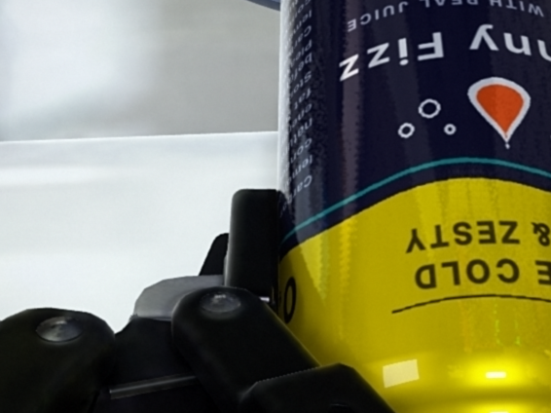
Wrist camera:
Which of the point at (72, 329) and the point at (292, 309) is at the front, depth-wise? point at (72, 329)
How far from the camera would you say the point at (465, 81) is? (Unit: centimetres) 13.6
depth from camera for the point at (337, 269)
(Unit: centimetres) 12.9
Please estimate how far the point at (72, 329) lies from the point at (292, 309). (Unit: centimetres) 3.3
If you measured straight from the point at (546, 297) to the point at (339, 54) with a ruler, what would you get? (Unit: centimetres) 5.1
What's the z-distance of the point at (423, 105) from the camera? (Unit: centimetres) 13.5
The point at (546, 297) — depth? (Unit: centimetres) 11.8
